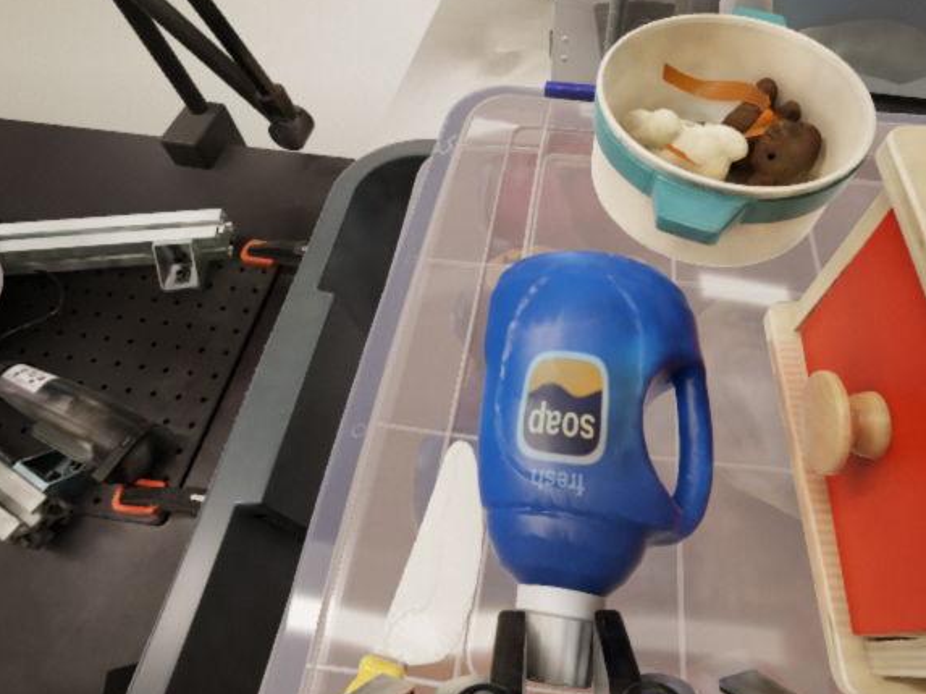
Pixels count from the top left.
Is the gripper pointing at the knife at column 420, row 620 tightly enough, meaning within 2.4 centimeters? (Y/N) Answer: N
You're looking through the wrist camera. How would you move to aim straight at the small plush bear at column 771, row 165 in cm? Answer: right: 11.0, up: 17.2
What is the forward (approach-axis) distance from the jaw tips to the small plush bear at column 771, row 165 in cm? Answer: 12.0
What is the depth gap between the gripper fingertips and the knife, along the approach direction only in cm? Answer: 4.1
